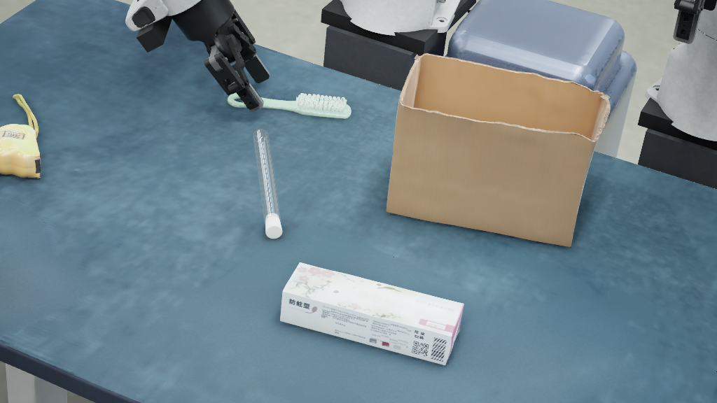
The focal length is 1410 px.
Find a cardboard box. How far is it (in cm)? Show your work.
Position in the image: (478, 114)
Edges: (395, 130), (588, 167)
Apparent size = sqrt((588 - 395)^2 + (167 - 130)^2) = 197 px
Physical size: about 23.0 cm
Depth = focal length * physical size / apparent size = 1410 * 23.0 / 197 = 164.6 cm
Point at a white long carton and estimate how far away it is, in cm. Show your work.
Position in the image: (311, 302)
Edges: (282, 290), (457, 335)
Apparent size = sqrt((457 - 282)^2 + (335 - 290)^2) = 181 px
Physical size: about 19.5 cm
Depth = focal length * physical size / apparent size = 1410 * 19.5 / 181 = 151.9 cm
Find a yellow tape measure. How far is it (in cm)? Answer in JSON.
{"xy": [23, 156], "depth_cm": 170.9}
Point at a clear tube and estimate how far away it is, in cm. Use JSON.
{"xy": [264, 169], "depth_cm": 175.9}
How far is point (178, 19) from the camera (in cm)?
181.2
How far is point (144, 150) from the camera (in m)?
1.804
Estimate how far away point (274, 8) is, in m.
3.723
